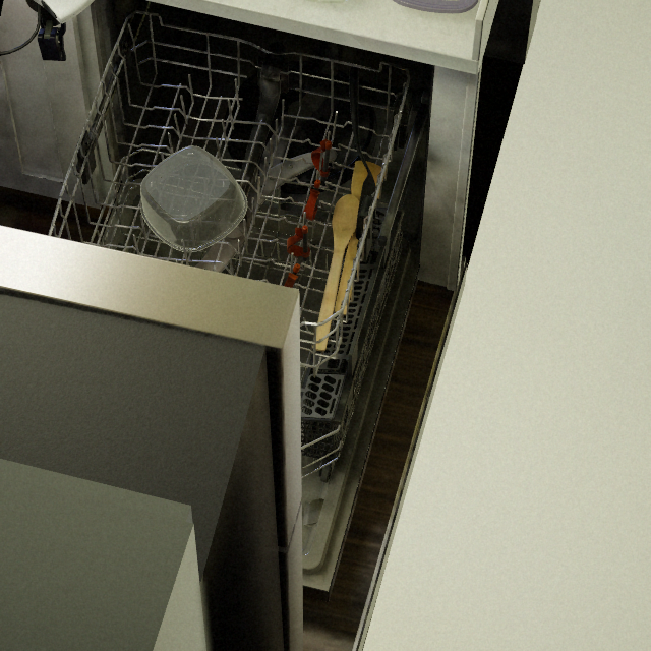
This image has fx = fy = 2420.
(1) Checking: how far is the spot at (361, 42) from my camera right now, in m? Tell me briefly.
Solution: Around 3.94 metres.
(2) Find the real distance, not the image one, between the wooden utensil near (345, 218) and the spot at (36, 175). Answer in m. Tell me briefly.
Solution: Estimated: 0.75 metres.
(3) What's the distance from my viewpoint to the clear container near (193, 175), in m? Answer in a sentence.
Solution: I'd estimate 4.13 metres.
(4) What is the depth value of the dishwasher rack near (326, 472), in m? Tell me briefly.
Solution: Estimated at 4.31 metres.
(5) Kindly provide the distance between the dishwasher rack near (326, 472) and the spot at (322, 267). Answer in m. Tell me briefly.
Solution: Close to 0.47 metres.
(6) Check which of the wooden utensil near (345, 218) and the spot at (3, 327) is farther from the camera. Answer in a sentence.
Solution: That's the wooden utensil near (345, 218).
